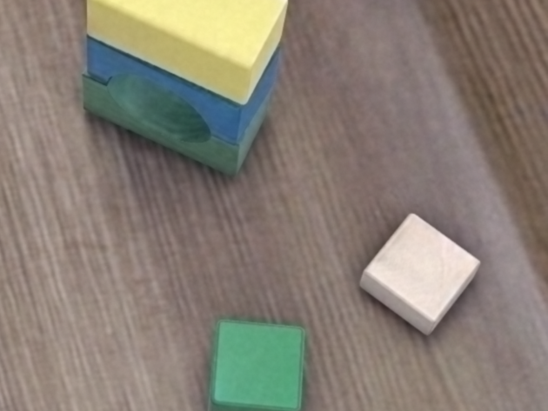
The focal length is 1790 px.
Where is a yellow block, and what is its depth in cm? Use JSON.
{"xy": [132, 6], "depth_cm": 57.8}
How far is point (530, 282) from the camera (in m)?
0.64
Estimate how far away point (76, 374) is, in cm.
61.8
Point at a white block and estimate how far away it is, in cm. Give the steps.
Location: (402, 275)
Edge pixels: (391, 310), (446, 237)
Apparent size = sqrt((446 - 391)^2 + (310 - 237)^2) = 91 px
Real size: about 3.2 cm
Depth = focal length * real size / apparent size = 1790 * 3.2 / 91 = 62.9 cm
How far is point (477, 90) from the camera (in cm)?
67.2
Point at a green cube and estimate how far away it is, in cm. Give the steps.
Location: (258, 365)
Edge pixels: (210, 373), (301, 382)
Apparent size = sqrt((301 - 210)^2 + (382 - 373)^2) = 91 px
Real size: about 3.0 cm
Depth = focal length * real size / apparent size = 1790 * 3.0 / 91 = 59.0 cm
